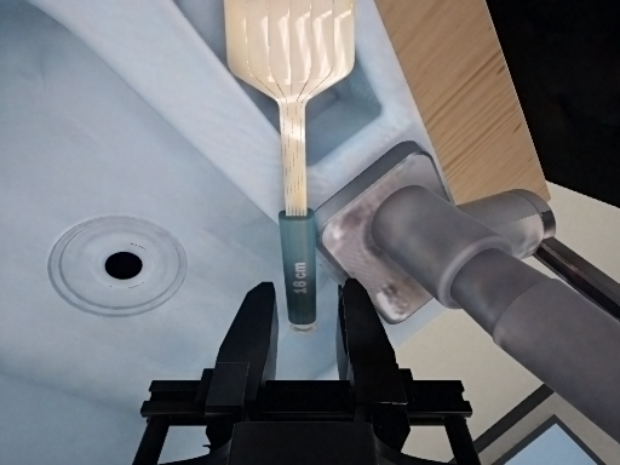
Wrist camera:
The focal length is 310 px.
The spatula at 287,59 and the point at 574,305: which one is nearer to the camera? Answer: I'd say the point at 574,305.
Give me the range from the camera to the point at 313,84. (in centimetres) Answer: Approximately 9.9 centimetres.
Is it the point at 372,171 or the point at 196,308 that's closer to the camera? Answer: The point at 372,171 is nearer the lens.
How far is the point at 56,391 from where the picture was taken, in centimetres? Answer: It's about 18.3 centimetres away.
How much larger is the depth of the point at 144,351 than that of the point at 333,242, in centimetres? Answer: Around 8.0 centimetres deeper.
